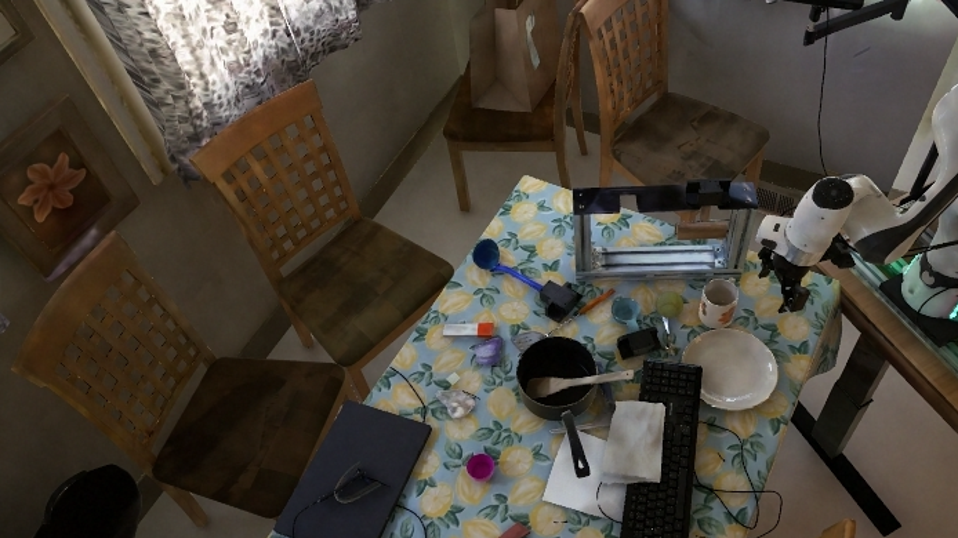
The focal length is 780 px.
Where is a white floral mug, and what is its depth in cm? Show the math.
Location: (722, 297)
Opposite edges: (713, 328), (723, 278)
Size in the image = √((723 − 713)² + (328 − 278)²) = 51 px
Actual size ≈ 12.1 cm
Depth = focal length × actual size / size in the image = 780 × 12.1 / 51 = 185.1 cm
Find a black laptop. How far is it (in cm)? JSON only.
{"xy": [362, 436], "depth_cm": 178.9}
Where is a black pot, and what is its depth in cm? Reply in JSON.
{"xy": [570, 363], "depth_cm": 188.0}
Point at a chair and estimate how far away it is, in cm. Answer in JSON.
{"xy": [475, 137], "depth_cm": 283.9}
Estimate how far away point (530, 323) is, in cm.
196.0
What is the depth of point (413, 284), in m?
2.44
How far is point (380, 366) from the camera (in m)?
2.81
